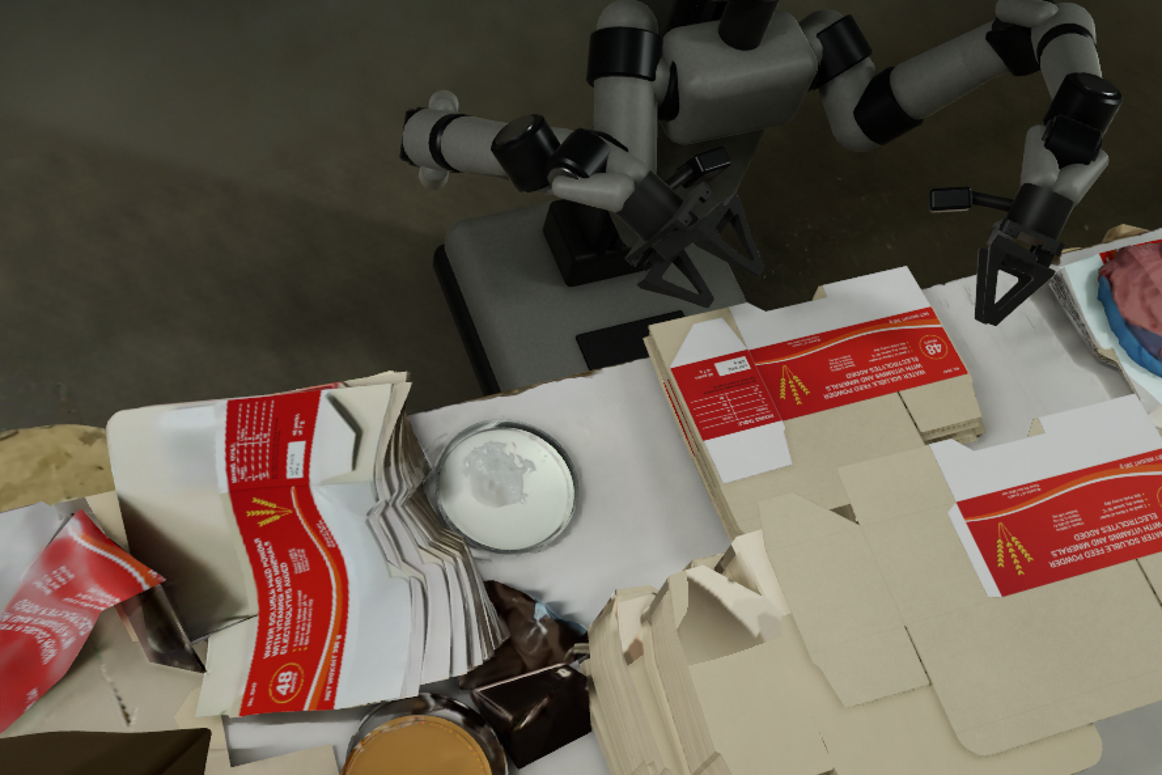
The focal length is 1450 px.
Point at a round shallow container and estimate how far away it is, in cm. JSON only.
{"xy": [503, 487], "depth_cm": 147.9}
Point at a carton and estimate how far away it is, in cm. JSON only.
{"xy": [432, 656], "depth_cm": 132.3}
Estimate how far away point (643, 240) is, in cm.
146.0
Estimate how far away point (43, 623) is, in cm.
130.6
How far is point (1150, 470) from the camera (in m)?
1.324
